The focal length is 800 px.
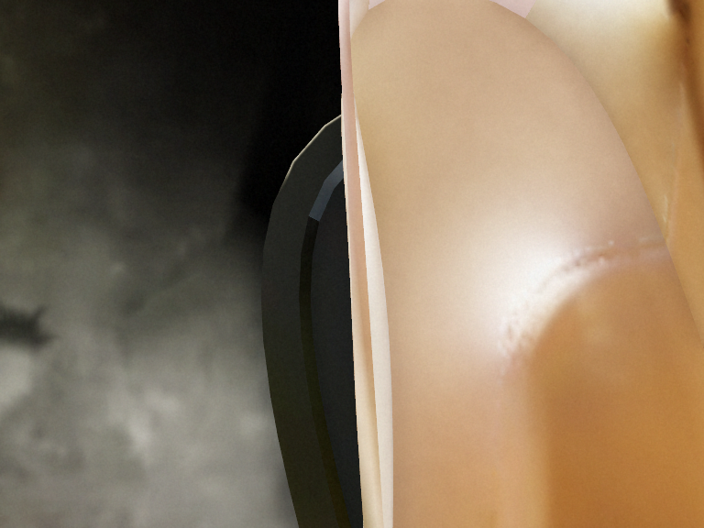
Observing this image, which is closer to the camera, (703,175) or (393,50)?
(703,175)

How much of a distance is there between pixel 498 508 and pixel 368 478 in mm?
46

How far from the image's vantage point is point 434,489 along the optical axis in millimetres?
135

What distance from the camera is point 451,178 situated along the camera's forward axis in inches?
5.52

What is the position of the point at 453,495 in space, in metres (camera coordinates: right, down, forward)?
(0.017, 0.039, 0.135)

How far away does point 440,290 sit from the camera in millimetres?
138

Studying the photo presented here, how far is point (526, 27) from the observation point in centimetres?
14.1

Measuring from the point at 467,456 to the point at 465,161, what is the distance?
5.1 cm

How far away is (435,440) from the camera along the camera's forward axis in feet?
0.446

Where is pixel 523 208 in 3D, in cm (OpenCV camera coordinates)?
(3.0, -1.0, 14.0)

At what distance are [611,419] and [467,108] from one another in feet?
0.195

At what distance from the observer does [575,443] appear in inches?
5.38

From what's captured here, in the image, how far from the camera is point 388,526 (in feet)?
0.406

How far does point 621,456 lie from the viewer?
13.7 centimetres

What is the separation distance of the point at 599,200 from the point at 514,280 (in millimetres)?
21

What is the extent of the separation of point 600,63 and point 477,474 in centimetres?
7.2

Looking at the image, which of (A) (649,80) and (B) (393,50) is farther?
(B) (393,50)

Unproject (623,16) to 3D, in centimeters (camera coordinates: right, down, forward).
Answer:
(4.0, -3.6, 11.8)

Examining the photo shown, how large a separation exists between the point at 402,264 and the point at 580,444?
0.142 ft

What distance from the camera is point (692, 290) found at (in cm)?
13.4
